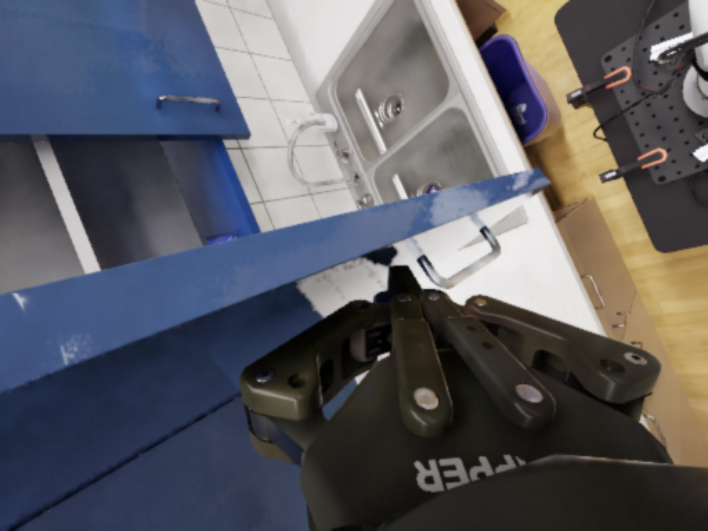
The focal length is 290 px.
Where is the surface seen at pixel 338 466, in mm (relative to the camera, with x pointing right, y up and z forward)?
(-3, -42, 62)

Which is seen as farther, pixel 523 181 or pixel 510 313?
pixel 523 181

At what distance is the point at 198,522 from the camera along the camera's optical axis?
15.55 inches

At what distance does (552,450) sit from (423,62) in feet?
3.981

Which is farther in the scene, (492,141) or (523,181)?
(492,141)

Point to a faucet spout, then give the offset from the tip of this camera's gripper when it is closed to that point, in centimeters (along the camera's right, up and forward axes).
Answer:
(318, 122), offset (-14.0, 47.7, 79.1)

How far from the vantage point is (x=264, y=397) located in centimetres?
7.9

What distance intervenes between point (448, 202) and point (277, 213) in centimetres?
93.5

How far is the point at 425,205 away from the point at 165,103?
593mm

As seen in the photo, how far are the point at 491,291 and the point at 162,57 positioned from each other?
1.002 metres

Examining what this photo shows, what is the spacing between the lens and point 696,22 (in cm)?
31.5

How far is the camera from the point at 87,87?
46.2cm

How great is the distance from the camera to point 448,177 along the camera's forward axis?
3.500ft

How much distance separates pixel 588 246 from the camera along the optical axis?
102.5 cm

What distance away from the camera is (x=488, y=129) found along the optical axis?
2.656 feet

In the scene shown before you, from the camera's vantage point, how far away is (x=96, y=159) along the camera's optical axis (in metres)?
0.742

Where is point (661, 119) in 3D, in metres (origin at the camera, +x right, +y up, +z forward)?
(0.625, 0.296, 0.598)

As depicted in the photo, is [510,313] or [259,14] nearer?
[510,313]

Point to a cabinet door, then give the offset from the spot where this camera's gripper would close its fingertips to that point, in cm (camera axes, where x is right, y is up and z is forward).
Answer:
[591, 231], offset (86.1, 13.6, 92.9)
